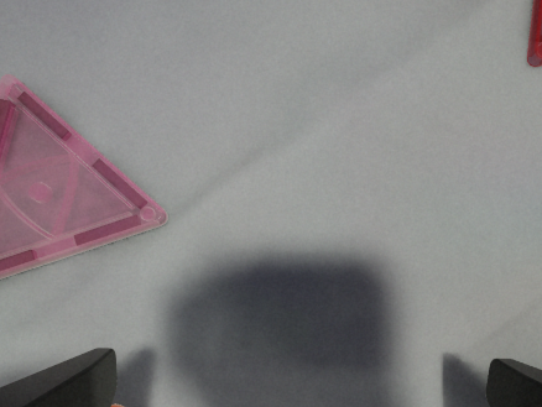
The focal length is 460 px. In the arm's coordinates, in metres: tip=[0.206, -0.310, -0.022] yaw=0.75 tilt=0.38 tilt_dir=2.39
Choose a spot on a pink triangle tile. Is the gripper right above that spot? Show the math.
Pink triangle tile: pixel (35, 219)
Spot straight below the gripper: (294, 360)
Error right in the picture ~ -0.081 m
Error up in the picture ~ 0.041 m
Picture right, in the arm's axes = (cos(yaw), sin(yaw)) = (cos(0.75), sin(0.75)) = (0.732, 0.682)
Picture up, in the arm's axes = (-sin(yaw), cos(yaw)) = (-0.682, 0.732)
Move = error right * picture right + error up * picture up = -0.081 * (0.732, 0.682) + 0.041 * (-0.682, 0.732) = (-0.087, -0.025) m
Target = tip + move = (0.206, -0.310) + (-0.087, -0.025) = (0.119, -0.335) m
Length of the move = sqrt((-0.087)**2 + (-0.025)**2) = 0.091 m
Lined up (within 0.02 m)? 0.091 >= 0.02, so no
